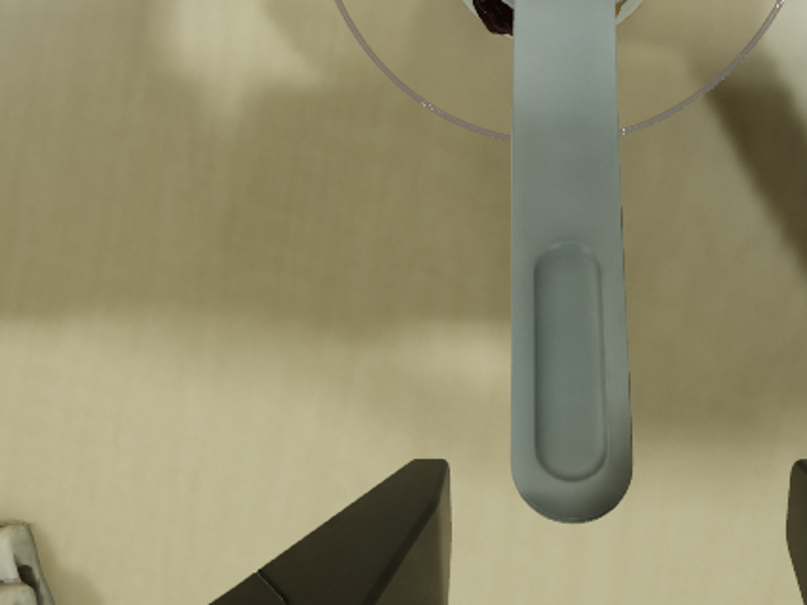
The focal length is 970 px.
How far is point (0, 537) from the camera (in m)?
0.29
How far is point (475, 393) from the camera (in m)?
0.27
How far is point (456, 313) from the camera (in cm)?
26.4
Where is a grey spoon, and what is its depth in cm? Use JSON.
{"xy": [574, 423], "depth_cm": 15.2}
